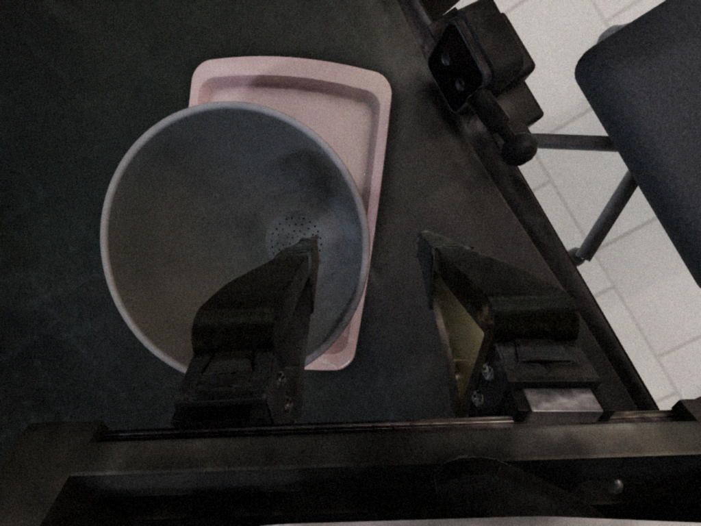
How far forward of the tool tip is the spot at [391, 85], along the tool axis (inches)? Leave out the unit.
5

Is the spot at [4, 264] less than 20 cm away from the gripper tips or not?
No

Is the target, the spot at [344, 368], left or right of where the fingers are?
left

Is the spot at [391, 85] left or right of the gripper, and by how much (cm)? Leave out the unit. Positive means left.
-2

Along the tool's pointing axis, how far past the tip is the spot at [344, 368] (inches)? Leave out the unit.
1

